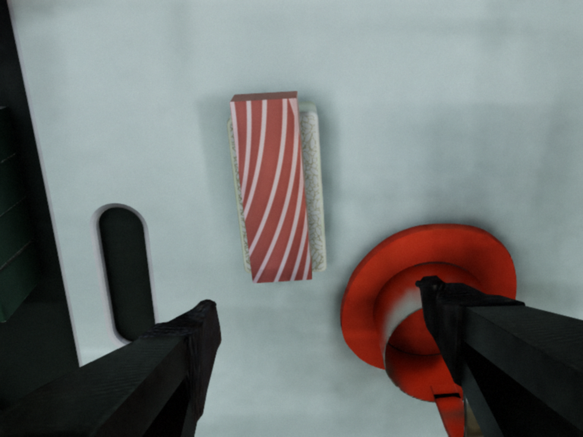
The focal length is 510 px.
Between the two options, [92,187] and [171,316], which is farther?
[171,316]

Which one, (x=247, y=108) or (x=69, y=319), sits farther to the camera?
(x=69, y=319)

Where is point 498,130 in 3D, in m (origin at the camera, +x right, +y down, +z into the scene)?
(0.090, -0.038, 0.221)

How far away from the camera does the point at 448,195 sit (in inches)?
9.19

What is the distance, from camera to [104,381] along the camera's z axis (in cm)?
9.2

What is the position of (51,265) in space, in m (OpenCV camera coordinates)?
(-0.121, 0.024, 0.257)

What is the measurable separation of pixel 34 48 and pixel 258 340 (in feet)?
0.56

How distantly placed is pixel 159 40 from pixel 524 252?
0.19 metres

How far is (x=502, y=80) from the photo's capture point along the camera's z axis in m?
0.21

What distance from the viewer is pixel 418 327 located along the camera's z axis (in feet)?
0.82

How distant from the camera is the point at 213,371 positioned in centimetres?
27.4

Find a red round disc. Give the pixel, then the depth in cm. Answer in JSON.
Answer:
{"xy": [362, 287], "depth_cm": 24.2}

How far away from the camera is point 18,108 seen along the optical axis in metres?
0.23

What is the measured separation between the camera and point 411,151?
0.739 feet

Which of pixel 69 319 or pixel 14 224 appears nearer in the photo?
pixel 14 224

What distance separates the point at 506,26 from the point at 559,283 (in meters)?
0.13

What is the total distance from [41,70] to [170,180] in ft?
0.23

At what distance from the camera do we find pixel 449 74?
0.696 feet
